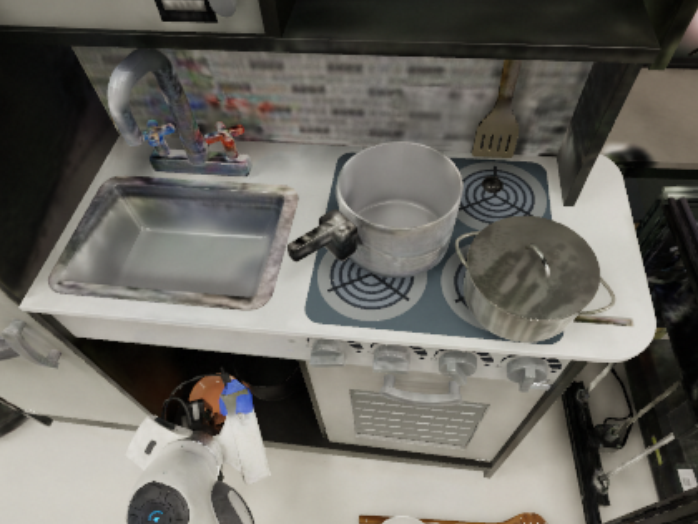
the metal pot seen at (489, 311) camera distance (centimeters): 43.7
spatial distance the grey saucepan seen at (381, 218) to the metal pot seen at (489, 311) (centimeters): 18.1
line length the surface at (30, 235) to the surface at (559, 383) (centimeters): 60.0
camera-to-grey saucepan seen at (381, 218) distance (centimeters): 56.1
